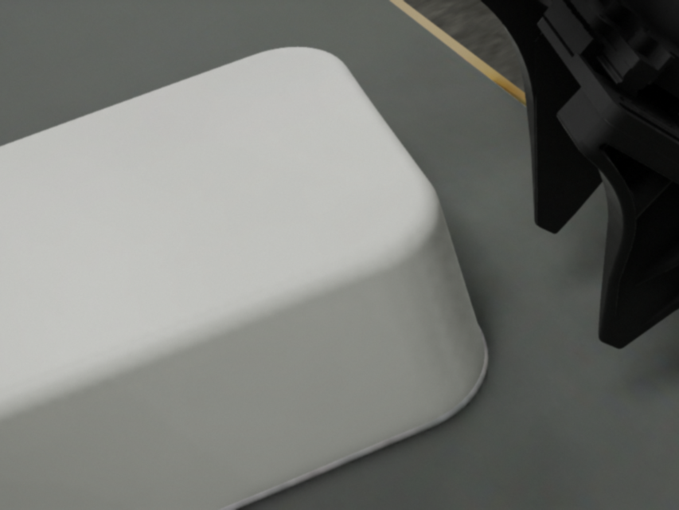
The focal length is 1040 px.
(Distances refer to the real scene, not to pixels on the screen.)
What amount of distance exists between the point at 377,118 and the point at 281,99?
5.4 centimetres

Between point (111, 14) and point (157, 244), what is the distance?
0.435 m

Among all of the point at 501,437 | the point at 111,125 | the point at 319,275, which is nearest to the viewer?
the point at 319,275

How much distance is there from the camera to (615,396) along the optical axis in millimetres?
432

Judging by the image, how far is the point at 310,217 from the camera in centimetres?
41.8

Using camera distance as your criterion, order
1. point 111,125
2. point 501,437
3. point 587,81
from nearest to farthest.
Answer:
point 587,81
point 501,437
point 111,125

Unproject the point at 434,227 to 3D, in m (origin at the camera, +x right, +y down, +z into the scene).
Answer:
(0.037, -0.011, 0.407)

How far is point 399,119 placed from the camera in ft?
2.026

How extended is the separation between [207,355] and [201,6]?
0.456m

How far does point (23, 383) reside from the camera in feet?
1.259

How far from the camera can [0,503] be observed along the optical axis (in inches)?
15.82

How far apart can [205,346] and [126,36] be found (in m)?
0.448

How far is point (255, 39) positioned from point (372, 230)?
1.192 feet

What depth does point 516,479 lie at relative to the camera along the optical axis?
0.414 meters

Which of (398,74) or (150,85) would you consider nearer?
(398,74)

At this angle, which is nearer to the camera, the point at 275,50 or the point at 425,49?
the point at 275,50

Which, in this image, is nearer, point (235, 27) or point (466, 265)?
point (466, 265)

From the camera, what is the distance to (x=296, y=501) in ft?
1.413

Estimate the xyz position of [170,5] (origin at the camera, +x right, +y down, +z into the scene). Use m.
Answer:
(-0.129, -0.191, 0.798)

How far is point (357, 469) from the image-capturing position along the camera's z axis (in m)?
0.436

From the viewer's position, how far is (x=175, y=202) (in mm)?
447

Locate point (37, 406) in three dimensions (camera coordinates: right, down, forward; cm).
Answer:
(-11.1, 5.6, 38.4)
